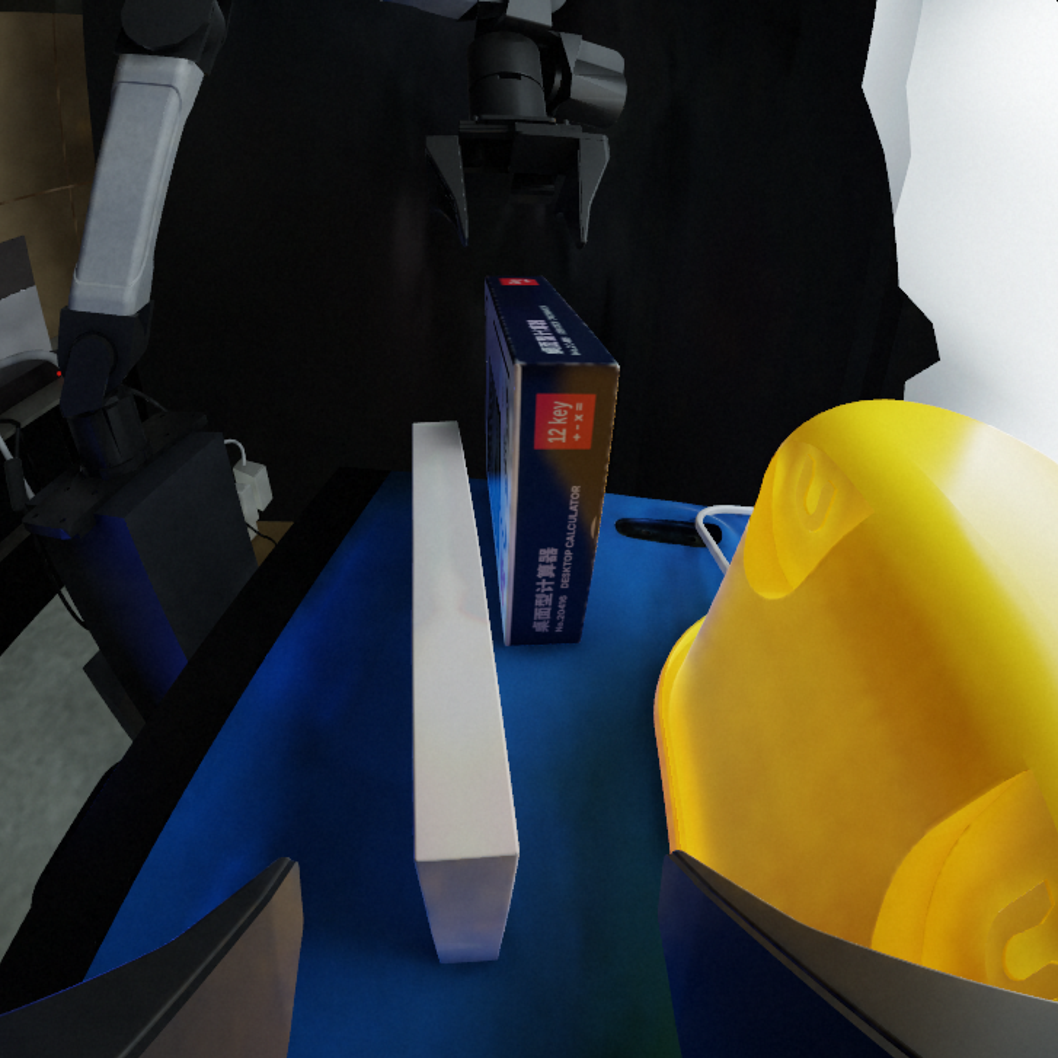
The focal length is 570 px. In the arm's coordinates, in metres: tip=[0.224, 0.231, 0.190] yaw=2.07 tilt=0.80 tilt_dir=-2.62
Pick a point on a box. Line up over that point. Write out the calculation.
Box: pixel (447, 766)
Where the gripper would land: (477, 997)
Error right in the picture: about -0.006 m
Error up in the picture: about 0.032 m
Picture right, in the arm's axes = (cos(yaw), sin(yaw)) = (cos(2.07), sin(2.07)) = (-0.479, 0.878)
Picture up, in the arm's axes = (-sin(yaw), cos(yaw)) = (-0.878, -0.479)
Move = error right * picture right + error up * picture up = -0.006 * (-0.479, 0.878) + 0.032 * (-0.878, -0.479) = (-0.025, -0.021) m
Target = tip + move = (0.224, 0.231) + (-0.025, -0.021) = (0.199, 0.210) m
Distance to move = sqrt((-0.025)^2 + (-0.021)^2) = 0.033 m
Lined up to begin with (within 0.02 m)? 0.033 >= 0.02, so no
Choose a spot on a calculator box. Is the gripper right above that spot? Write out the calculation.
Calculator box: pixel (547, 409)
Where the gripper would land: (477, 997)
Error right in the picture: about 0.029 m
Error up in the picture: about 0.156 m
Picture right, in the arm's axes = (cos(yaw), sin(yaw)) = (cos(2.07), sin(2.07)) = (-0.479, 0.878)
Picture up, in the arm's axes = (-sin(yaw), cos(yaw)) = (-0.878, -0.479)
Move = error right * picture right + error up * picture up = 0.029 * (-0.479, 0.878) + 0.156 * (-0.878, -0.479) = (-0.151, -0.049) m
Target = tip + move = (0.224, 0.231) + (-0.151, -0.049) = (0.073, 0.182) m
Distance to move = sqrt((-0.151)^2 + (-0.049)^2) = 0.159 m
Lined up (within 0.02 m)? 0.159 >= 0.02, so no
